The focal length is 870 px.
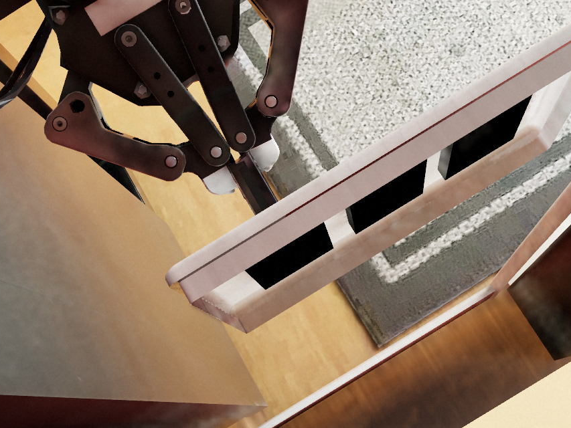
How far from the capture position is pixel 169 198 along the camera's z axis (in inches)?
62.74

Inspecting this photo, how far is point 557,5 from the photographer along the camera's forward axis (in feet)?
5.171

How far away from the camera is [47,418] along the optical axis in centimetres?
56.2

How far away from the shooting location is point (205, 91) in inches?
13.90

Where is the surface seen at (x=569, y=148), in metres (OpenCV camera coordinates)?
(0.493, -0.113, 1.516)

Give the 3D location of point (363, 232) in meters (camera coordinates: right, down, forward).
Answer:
(0.037, 0.009, 0.410)

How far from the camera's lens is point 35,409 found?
521 millimetres

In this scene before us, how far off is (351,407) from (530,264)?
407 millimetres

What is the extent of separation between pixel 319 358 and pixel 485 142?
1173mm

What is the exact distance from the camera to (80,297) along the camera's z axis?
27.55 inches

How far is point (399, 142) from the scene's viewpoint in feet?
0.952

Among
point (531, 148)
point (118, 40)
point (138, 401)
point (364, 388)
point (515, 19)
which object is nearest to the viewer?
point (118, 40)

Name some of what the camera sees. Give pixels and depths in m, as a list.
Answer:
- switch plate (261, 252): 0.291 m

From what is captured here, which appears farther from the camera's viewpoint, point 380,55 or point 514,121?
point 380,55

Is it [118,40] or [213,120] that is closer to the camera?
[118,40]

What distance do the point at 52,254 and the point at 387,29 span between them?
105.6 centimetres

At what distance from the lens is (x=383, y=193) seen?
0.340 metres

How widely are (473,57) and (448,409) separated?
625mm
